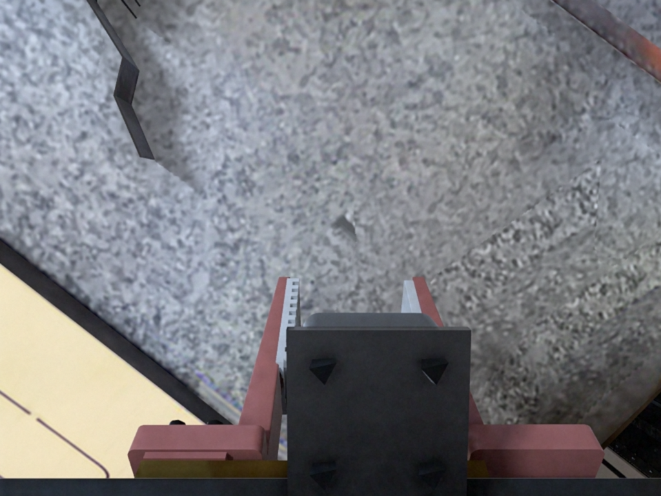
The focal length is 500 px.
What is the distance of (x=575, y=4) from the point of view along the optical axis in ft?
0.77

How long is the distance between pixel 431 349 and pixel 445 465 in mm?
18

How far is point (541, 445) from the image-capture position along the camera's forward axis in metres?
0.10

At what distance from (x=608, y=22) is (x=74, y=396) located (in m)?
0.30

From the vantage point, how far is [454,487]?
7.5cm

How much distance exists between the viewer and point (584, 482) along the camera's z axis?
0.288ft

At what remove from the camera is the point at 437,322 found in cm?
14.6

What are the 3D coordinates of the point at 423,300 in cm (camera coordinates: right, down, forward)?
(2.9, 1.6, 15.5)

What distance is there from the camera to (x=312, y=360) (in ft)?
0.24

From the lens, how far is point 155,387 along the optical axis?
8.51 inches

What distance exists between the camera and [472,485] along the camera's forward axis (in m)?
0.09

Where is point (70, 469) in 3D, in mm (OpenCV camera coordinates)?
(-113, 97, 216)

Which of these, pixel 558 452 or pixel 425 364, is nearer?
pixel 425 364

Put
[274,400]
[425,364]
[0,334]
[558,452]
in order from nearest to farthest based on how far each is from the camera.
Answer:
[425,364]
[558,452]
[274,400]
[0,334]

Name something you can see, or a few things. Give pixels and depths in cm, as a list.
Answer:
- saw blade [622, 35]: 24.0 cm
- bent strip [123, 80]: 19.9 cm

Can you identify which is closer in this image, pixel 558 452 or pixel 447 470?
pixel 447 470
